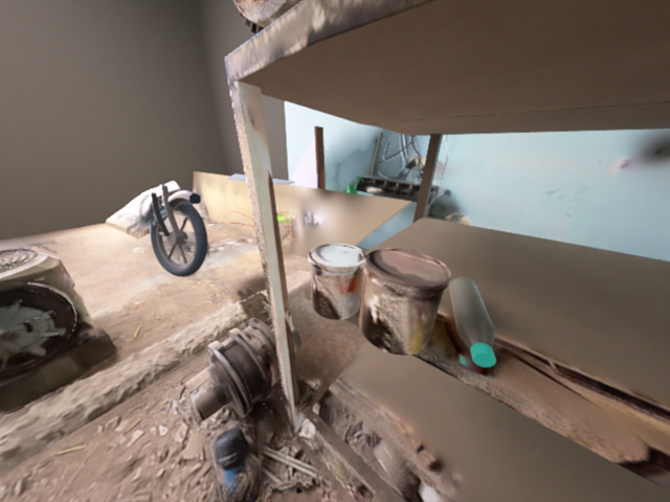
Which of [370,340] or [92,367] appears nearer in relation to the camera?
[370,340]

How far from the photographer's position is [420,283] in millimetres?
224

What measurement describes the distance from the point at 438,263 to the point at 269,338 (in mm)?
576

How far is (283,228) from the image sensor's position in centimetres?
177.2

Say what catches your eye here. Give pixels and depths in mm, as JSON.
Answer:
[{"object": "brown tin", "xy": [407, 326], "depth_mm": 234}, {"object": "white lidded tin", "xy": [341, 271], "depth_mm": 268}, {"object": "little bottle", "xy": [468, 299], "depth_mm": 295}]

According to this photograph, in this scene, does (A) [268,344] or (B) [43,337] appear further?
(B) [43,337]

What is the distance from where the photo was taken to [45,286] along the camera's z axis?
69.5cm

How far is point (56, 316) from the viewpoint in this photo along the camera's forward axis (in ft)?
2.36

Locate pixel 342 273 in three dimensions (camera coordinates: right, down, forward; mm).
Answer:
(10, 30, 273)

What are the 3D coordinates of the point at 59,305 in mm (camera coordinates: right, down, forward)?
(-969, 193, 722)

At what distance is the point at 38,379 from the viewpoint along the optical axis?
72.7cm

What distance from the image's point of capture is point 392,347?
9.88 inches

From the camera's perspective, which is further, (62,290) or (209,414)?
(62,290)

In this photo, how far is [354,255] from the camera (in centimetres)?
30.7

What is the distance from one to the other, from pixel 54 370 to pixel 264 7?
1294 mm

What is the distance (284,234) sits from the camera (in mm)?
1801

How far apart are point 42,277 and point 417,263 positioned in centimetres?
118.0

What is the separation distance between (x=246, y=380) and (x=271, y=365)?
78 mm
